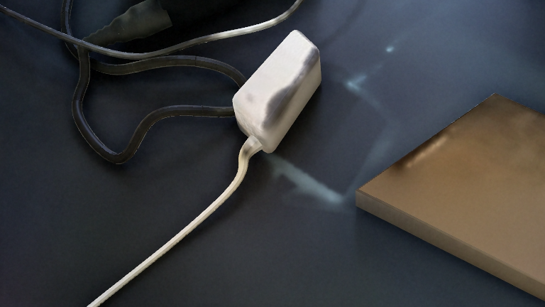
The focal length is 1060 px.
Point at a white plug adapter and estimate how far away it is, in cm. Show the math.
Position in the image: (295, 73)
Endpoints: (244, 133), (319, 50)
Span in the image = √((319 − 244)² + (133 − 50)²) = 112 px
Actual span ≈ 6.1 cm
Distance = focal length × actual span / span in the image = 1060 × 6.1 / 112 = 57.7 cm
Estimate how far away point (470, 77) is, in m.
0.598
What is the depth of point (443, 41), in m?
0.611
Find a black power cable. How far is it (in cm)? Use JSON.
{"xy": [167, 50], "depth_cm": 59.5}
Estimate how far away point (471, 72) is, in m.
0.600
